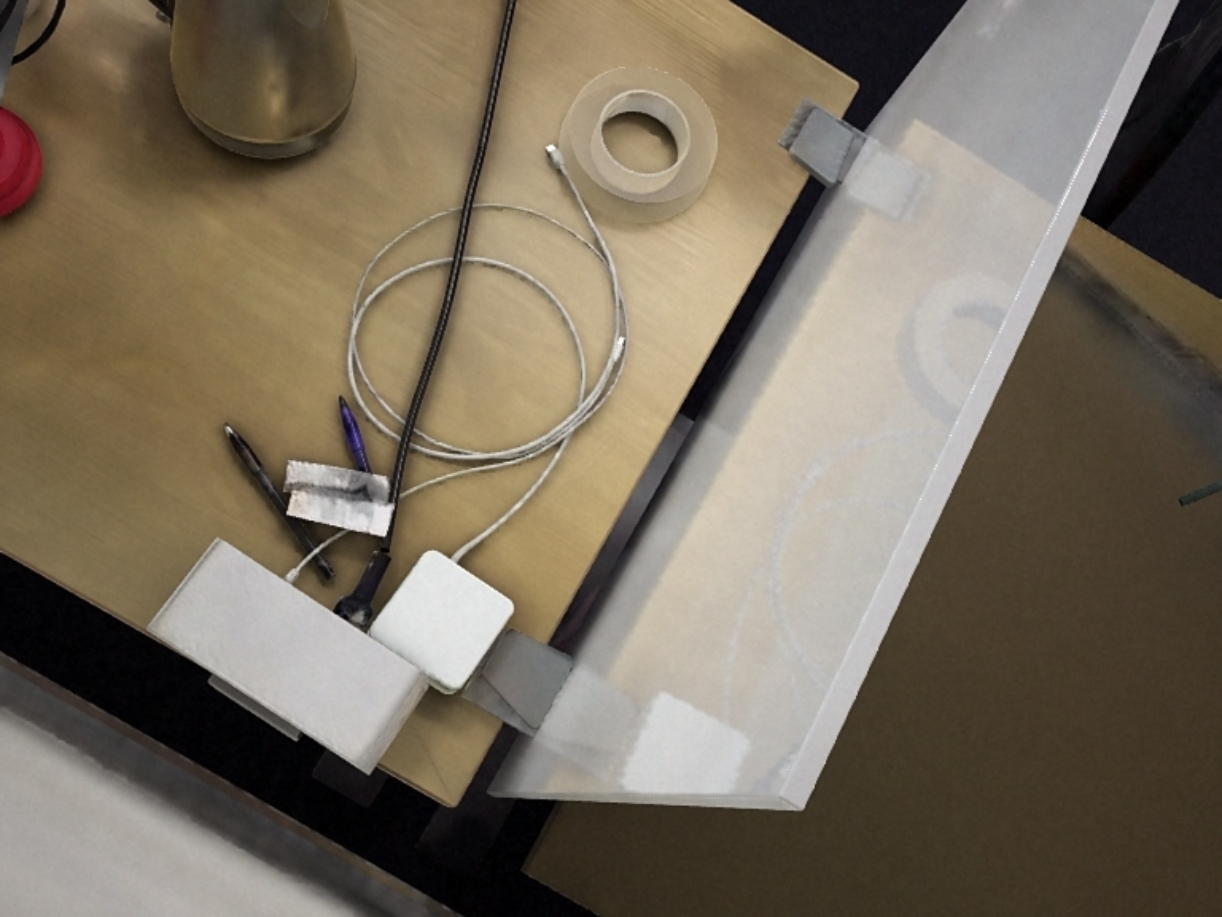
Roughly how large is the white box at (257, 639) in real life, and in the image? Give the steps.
Actual size ≈ 18.0 cm
Edge pixels: (178, 587), (398, 732)
Size in pixels = sqrt((398 - 178)^2 + (732 - 587)^2) = 263 px
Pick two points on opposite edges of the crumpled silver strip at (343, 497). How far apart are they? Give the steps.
Actual size ≈ 8.3 cm
Edge pixels: (283, 486), (394, 508)
Size in pixels = sqrt((394 - 283)^2 + (508 - 486)^2) = 113 px
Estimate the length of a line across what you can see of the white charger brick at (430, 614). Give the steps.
Actual size ≈ 7.8 cm
Edge pixels: (396, 591), (485, 652)
Size in pixels = sqrt((485 - 396)^2 + (652 - 591)^2) = 108 px
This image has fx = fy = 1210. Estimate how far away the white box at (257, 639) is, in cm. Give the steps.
Depth = focal length * actual size / size in pixels = 1210 * 18.0 / 263 = 82.8 cm
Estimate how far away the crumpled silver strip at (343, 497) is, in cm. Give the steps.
Depth = focal length * actual size / size in pixels = 1210 * 8.3 / 113 = 88.9 cm
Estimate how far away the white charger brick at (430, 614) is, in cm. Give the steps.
Depth = focal length * actual size / size in pixels = 1210 * 7.8 / 108 = 87.4 cm
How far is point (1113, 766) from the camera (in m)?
1.000
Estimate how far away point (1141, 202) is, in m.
2.189
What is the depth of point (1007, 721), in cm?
99.0
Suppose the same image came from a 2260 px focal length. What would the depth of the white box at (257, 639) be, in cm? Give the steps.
Depth = focal length * actual size / size in pixels = 2260 * 18.0 / 263 = 154.7 cm
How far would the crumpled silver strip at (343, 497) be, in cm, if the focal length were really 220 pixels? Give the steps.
Depth = focal length * actual size / size in pixels = 220 * 8.3 / 113 = 16.2 cm
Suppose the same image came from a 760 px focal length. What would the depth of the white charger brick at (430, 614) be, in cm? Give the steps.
Depth = focal length * actual size / size in pixels = 760 * 7.8 / 108 = 54.9 cm
